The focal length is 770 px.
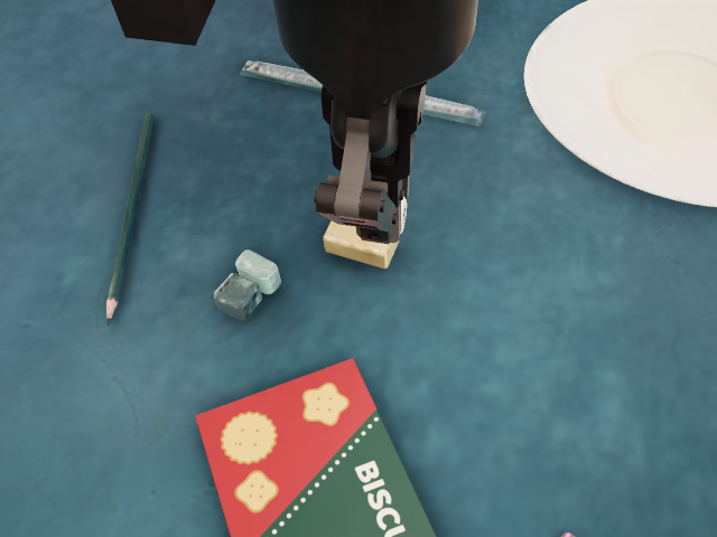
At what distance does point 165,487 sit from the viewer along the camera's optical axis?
1.361 feet

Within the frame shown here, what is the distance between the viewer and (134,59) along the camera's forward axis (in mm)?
606

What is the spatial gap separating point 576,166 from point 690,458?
0.680ft

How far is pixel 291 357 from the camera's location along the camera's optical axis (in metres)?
0.45

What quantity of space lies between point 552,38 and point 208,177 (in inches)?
10.70

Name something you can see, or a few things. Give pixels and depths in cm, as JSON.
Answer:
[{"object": "green pencil", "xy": [113, 300], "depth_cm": 47.5}, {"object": "long thin translucent strip", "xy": [299, 81], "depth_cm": 57.4}]

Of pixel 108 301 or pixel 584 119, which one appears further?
pixel 584 119

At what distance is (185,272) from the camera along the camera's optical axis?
19.35 inches

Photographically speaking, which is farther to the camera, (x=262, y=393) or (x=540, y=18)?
(x=540, y=18)

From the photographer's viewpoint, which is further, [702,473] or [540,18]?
[540,18]

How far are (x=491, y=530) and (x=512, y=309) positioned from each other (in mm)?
132

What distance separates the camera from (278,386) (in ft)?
1.39

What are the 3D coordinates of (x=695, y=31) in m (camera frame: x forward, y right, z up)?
(0.574, 0.252, 0.177)

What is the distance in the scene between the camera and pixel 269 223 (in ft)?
1.67

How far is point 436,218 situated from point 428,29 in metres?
0.25

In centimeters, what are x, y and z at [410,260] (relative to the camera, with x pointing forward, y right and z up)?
(48.6, 3.3, 0.5)

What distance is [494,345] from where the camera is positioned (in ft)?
1.48

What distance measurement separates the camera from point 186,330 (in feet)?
1.53
